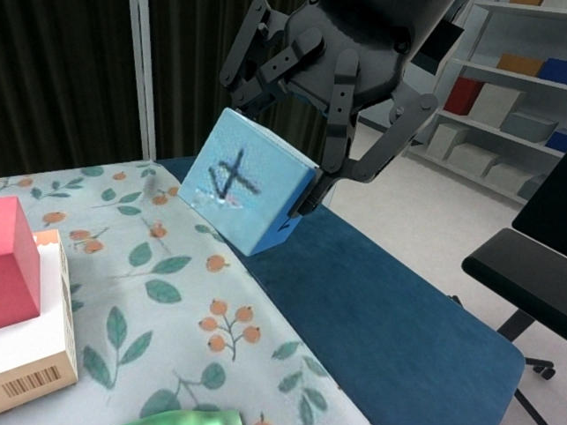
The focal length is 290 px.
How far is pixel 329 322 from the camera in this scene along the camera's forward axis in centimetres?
32.4

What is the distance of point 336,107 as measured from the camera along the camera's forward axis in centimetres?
17.2

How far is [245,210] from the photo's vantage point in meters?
0.182

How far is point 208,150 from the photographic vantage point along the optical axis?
189 mm

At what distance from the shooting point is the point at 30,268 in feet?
0.722

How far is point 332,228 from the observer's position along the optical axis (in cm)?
47.3

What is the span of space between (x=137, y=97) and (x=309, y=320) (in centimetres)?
66.9

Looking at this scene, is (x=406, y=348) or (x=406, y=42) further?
(x=406, y=348)

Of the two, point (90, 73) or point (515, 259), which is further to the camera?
point (515, 259)

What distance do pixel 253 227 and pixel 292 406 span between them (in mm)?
168

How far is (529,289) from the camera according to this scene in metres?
0.866

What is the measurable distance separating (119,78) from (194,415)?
2.273 ft

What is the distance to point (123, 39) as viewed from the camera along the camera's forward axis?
24.37 inches

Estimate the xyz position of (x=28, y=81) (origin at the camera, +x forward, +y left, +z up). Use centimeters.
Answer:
(52.6, 46.7, 23.9)

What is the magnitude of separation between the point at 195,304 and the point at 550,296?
3.364 feet

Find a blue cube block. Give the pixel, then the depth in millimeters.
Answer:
(254,186), 179 millimeters

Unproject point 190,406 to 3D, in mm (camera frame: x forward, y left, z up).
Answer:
(232, 75, -154)

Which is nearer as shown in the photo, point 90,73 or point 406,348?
point 406,348
